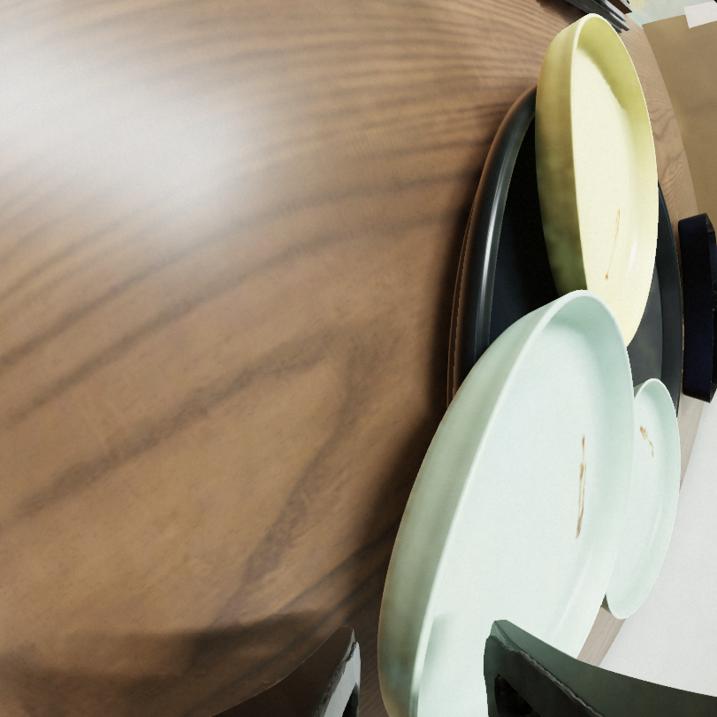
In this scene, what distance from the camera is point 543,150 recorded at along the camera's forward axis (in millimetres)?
120

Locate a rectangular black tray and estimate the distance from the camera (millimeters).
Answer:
(698,327), 391 millimeters

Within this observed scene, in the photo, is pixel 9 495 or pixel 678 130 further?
pixel 678 130

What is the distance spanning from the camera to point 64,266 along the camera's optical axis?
0.225 feet

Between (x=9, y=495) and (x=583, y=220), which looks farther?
(x=583, y=220)

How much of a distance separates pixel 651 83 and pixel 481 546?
0.697m

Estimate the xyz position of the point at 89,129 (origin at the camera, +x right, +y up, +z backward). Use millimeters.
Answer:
(-63, 52, -67)

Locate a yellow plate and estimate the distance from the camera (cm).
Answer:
(597,113), 16.3 cm

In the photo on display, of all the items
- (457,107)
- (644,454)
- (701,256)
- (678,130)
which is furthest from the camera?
(678,130)

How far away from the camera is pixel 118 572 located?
0.248 ft

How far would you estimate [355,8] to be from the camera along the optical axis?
0.341 ft

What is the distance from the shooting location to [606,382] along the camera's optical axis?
167mm

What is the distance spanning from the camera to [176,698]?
80 mm

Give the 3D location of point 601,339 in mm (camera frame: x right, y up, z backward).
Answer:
(103, 8, -148)

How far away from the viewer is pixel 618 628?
0.379 metres

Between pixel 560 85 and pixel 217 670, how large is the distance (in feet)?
0.730

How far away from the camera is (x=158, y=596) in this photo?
81 millimetres

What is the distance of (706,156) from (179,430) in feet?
3.142

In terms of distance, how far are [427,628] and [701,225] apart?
0.576 meters
